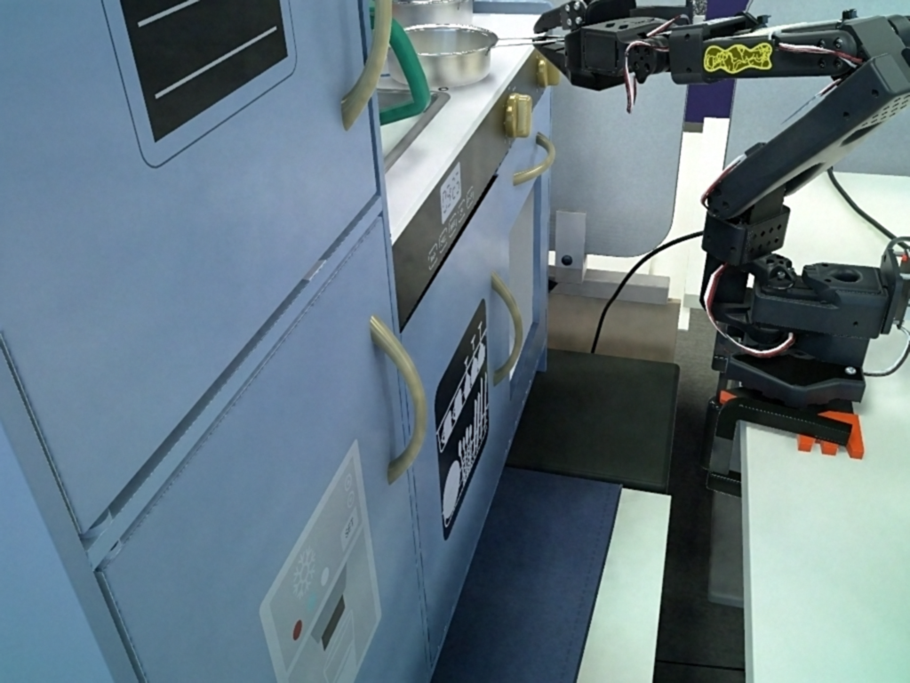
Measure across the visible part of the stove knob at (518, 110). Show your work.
True span ~ 3.7 cm
Edges: (517, 137), (519, 94)
Span in pixels = sqrt((519 - 517)**2 + (137 - 94)**2) = 43 px
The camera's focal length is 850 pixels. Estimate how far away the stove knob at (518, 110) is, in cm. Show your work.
Distance = focal length * true span / span in pixels = 850 * 3.7 / 43 = 73.1 cm
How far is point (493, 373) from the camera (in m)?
0.811
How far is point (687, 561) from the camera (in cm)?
180.5
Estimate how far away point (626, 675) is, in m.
0.771
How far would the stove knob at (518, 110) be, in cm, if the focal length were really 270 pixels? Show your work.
Distance = focal length * true span / span in pixels = 270 * 3.7 / 43 = 23.2 cm
